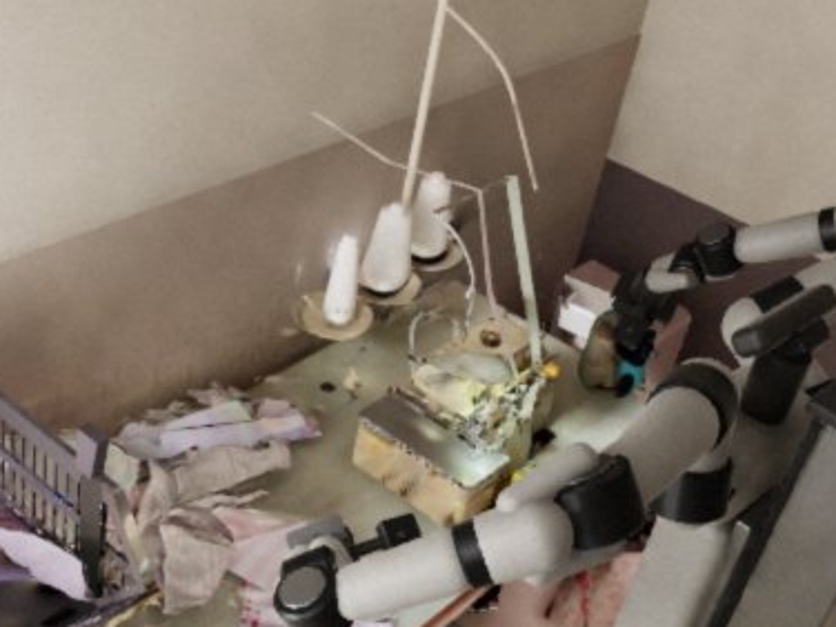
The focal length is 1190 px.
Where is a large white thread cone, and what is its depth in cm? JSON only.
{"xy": [387, 267], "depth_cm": 195.6}
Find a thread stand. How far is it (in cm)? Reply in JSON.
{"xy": [361, 321], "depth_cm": 191.1}
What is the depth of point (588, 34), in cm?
232.6
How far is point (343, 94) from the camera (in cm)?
182.5
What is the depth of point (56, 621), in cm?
132.7
